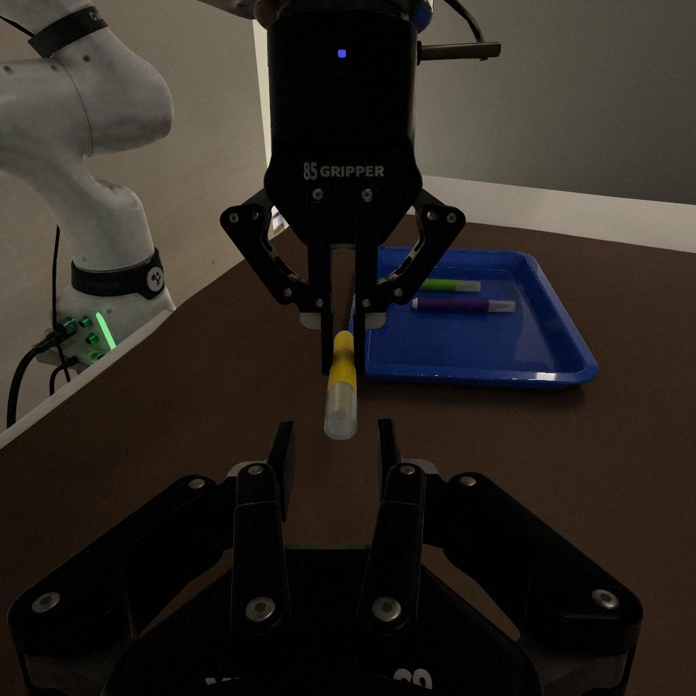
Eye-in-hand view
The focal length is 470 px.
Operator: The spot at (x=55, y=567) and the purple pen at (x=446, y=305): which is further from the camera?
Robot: The purple pen at (x=446, y=305) is deeper.
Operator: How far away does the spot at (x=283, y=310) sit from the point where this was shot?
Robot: Roughly 25.1 inches from the viewpoint.
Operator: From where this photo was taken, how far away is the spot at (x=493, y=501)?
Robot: Around 5.2 inches.
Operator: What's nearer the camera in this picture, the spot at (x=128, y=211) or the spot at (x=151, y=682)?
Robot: Closer: the spot at (x=151, y=682)
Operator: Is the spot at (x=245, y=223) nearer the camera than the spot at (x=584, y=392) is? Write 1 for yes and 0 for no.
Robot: 1
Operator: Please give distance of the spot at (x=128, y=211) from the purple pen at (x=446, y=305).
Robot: They're about 17.4 inches apart.
